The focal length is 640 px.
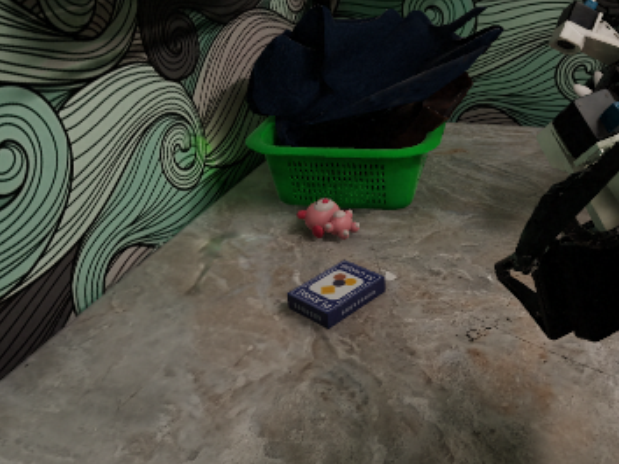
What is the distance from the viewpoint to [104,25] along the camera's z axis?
75.9 cm

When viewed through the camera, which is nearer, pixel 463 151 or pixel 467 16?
pixel 467 16

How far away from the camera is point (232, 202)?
94.1 cm

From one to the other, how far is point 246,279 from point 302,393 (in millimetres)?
212

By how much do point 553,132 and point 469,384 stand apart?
0.25 m

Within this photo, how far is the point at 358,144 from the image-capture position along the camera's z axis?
0.90m

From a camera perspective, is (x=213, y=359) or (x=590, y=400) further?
(x=213, y=359)

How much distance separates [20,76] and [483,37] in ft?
1.69

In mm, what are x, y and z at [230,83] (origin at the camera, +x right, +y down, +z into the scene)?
(-126, -238, 1030)

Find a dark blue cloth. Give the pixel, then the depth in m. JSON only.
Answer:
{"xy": [304, 65], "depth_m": 0.907}

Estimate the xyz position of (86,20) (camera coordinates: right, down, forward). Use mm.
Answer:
(-250, -238, 733)

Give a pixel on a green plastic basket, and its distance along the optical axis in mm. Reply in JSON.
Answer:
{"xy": [395, 191], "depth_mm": 849}

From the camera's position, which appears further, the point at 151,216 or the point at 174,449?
the point at 151,216

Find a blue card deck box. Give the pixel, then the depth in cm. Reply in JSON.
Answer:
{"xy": [328, 302], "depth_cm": 65.2}

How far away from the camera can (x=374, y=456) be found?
493 mm

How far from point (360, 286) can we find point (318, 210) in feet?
0.54

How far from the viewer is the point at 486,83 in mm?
1203

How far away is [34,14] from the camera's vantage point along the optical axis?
665mm

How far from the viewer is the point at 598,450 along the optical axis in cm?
47.6

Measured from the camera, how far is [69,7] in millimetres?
707
